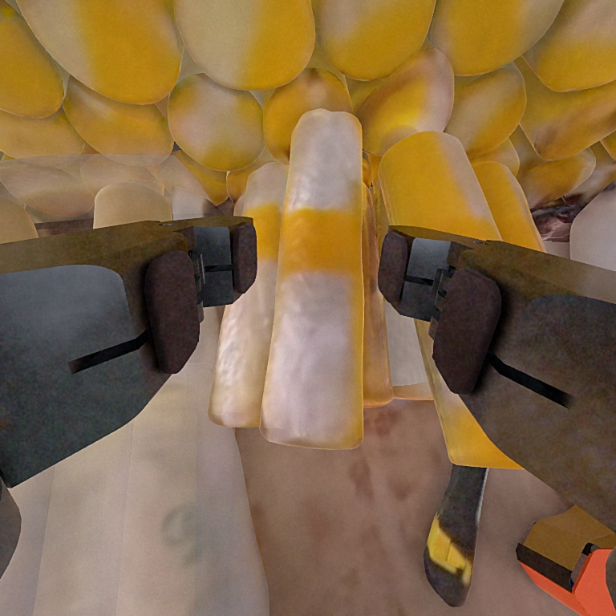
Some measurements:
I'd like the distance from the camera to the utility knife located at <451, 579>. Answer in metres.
0.222 metres

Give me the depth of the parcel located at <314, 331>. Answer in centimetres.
15.9 centimetres

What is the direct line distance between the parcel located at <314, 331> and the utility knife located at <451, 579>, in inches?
9.6 inches

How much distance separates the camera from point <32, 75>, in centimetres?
19.8 centimetres

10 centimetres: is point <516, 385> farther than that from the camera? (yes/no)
no

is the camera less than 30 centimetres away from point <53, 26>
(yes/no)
yes

